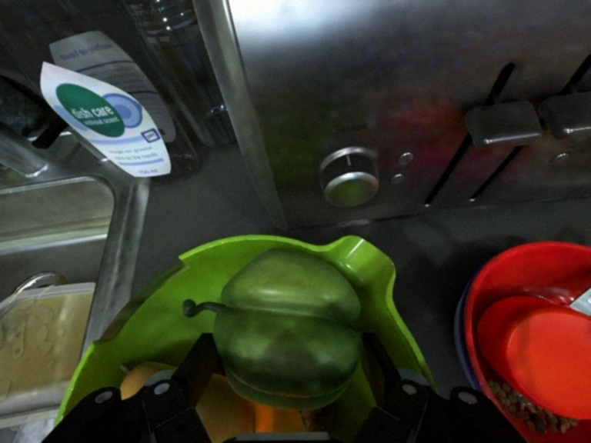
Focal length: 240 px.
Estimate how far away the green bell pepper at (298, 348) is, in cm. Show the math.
Physical size ≈ 8.3 cm
Edge pixels: (244, 265), (333, 401)
Size in the image = √((333 - 244)² + (401 - 265)²) = 163 px
Distance from the camera = focal length · physical size / size in the image = 240 · 8.3 / 163 = 12.2 cm
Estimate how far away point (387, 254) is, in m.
0.23
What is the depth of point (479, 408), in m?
0.08
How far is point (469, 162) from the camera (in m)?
0.15
